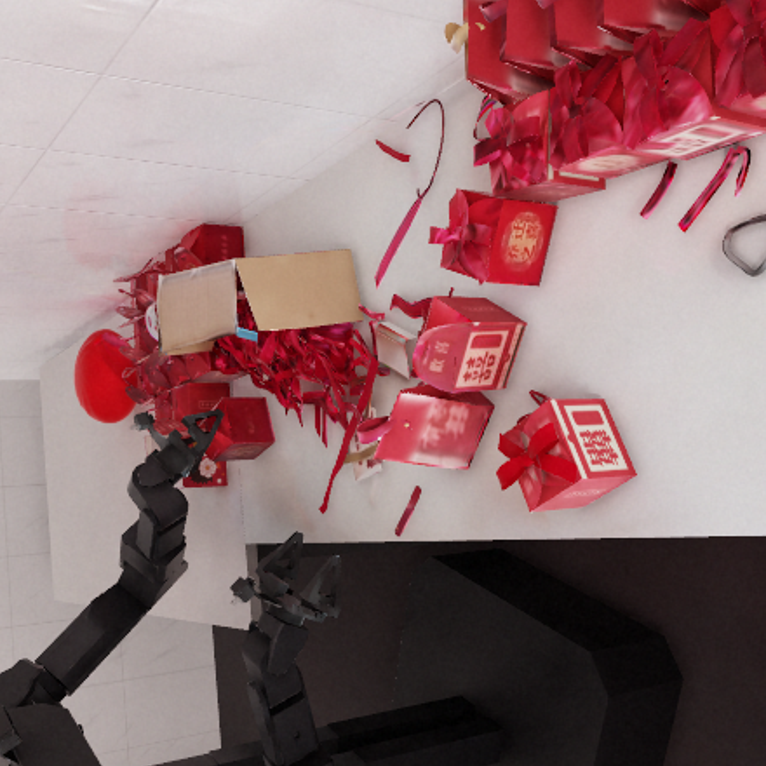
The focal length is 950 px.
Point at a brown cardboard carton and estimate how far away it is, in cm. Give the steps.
Position in the image: (296, 291)
Edge pixels: (246, 257), (260, 330)
Size in the image = √((260 - 246)² + (330 - 257)²) = 74 px
Physical size ≈ 11.4 cm
Depth = focal length × physical size / size in the image = 950 × 11.4 / 74 = 146.4 cm
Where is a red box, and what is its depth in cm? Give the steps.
Position in the image: (573, 451)
Edge pixels: (496, 475), (614, 424)
Size in the image = √((614 - 496)² + (475 - 424)²) = 129 px
Physical size ≈ 14.3 cm
Depth = focal length × physical size / size in the image = 950 × 14.3 / 129 = 105.3 cm
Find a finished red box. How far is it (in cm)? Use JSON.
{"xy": [678, 122], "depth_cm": 88.7}
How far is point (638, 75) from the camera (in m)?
0.92
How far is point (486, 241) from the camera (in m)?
1.09
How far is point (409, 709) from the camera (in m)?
2.03
